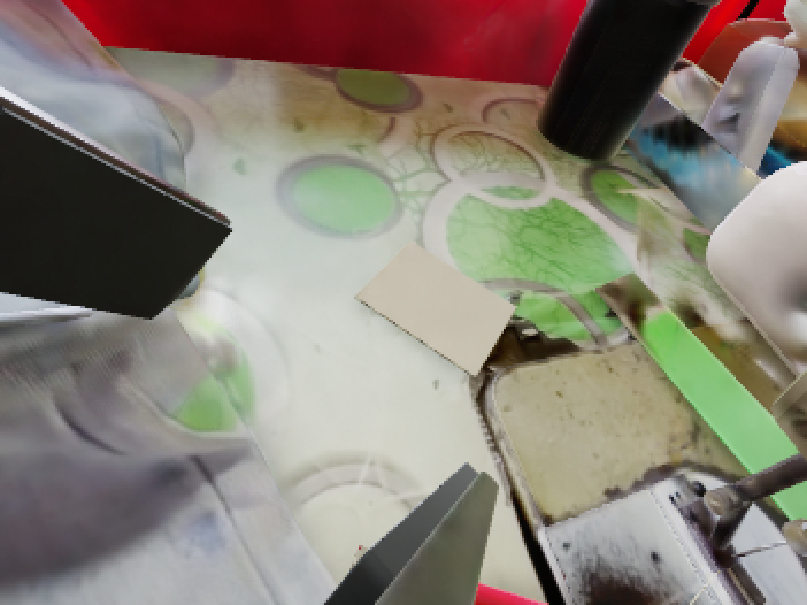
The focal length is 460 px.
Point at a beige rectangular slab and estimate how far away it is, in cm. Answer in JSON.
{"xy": [435, 290], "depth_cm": 22.0}
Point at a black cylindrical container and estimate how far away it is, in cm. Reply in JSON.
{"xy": [612, 49], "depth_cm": 29.5}
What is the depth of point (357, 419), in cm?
17.0
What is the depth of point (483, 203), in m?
0.282
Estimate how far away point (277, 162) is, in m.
0.259
